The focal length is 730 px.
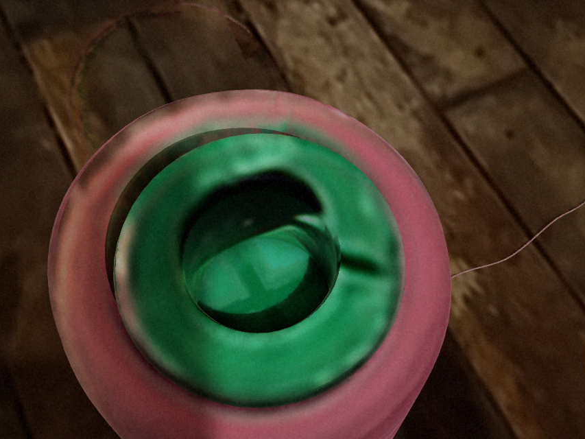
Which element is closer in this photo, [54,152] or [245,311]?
[245,311]

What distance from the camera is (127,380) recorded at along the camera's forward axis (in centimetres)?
7.2

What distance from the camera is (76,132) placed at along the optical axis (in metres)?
0.22

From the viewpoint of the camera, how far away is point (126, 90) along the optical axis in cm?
22.4

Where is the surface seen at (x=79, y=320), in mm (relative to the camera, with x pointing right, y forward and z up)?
(-22, 75, -10)

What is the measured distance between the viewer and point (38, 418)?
181mm

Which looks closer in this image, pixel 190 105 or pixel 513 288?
pixel 190 105

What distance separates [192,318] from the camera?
0.07 m

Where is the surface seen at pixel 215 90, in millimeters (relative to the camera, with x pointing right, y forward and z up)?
(-24, 224, 40)

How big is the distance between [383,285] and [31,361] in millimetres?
140

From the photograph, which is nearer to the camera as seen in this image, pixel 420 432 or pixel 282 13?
pixel 420 432

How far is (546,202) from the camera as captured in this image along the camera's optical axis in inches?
8.16

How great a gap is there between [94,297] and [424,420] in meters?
0.12

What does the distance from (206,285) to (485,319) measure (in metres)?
0.12

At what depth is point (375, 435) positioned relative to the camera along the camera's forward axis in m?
0.07

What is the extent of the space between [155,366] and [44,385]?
126mm

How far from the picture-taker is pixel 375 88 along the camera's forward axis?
225 mm
